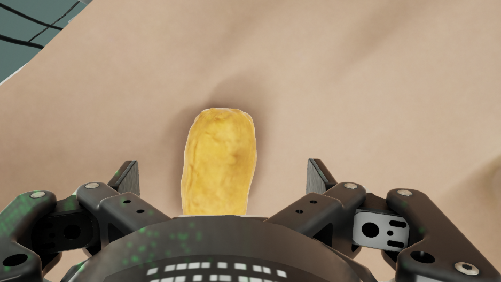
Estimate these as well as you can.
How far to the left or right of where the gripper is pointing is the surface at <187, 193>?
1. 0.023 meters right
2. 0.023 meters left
2. 0.023 meters left
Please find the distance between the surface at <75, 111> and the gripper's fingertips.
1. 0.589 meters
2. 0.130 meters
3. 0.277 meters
2. 0.130 meters
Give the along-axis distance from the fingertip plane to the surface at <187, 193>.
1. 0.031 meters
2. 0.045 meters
1. 0.031 meters
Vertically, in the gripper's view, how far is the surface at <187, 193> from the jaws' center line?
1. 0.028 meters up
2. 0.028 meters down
2. 0.028 meters down
